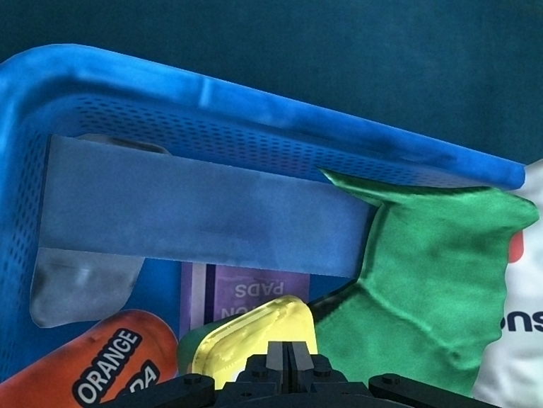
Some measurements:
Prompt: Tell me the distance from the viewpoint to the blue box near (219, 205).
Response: 0.275 metres

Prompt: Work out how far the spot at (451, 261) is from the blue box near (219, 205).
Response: 0.146 metres

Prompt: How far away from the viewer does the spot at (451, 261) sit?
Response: 0.322 metres

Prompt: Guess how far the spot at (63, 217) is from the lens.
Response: 0.245 metres

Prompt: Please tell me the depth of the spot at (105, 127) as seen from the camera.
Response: 0.289 metres

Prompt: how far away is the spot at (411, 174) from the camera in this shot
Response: 0.332 metres

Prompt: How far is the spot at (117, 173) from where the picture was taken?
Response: 0.252 metres

